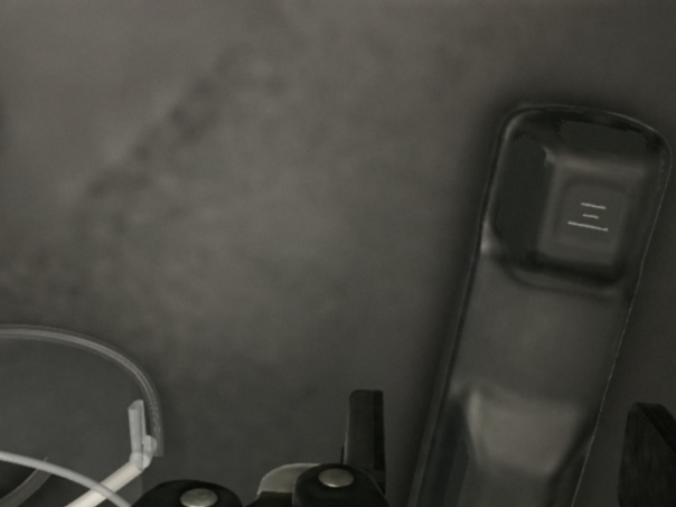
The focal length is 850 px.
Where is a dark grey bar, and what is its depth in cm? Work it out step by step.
Position in the image: (516, 319)
Edge pixels: (452, 310), (618, 348)
Apparent size = sqrt((618 - 452)^2 + (348 - 310)^2) = 170 px
Actual size: about 4.7 cm
Distance from the camera = focal length * actual size / apparent size = 850 * 4.7 / 170 = 23.5 cm
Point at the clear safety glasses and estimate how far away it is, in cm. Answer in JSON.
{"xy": [87, 422], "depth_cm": 23.8}
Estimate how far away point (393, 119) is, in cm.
23.8
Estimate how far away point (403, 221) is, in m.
0.249
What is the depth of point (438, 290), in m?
0.256
